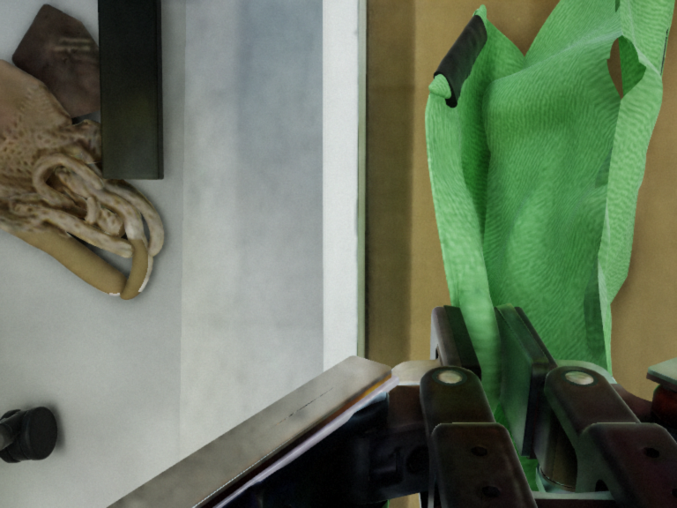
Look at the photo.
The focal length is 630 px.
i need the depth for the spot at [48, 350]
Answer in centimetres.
82.2
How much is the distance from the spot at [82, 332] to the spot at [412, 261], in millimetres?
656
